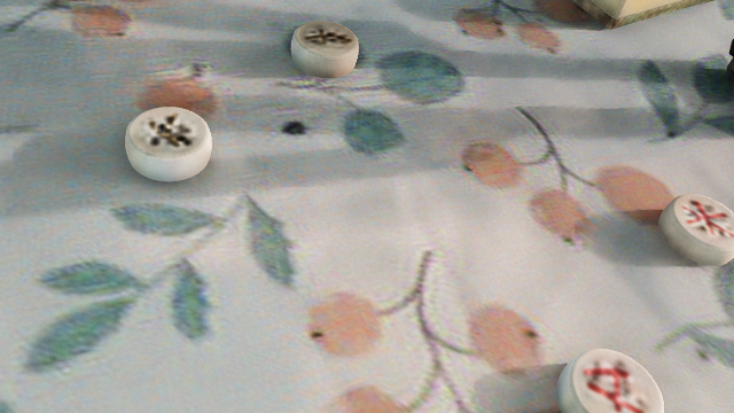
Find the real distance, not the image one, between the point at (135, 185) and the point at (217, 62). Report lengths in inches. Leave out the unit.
2.6
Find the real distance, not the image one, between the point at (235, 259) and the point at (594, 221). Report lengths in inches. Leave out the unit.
4.5
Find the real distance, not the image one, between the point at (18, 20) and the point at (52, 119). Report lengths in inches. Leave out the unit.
2.3
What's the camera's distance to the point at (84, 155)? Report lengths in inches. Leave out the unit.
7.9
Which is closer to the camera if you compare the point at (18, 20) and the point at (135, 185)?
point at (135, 185)
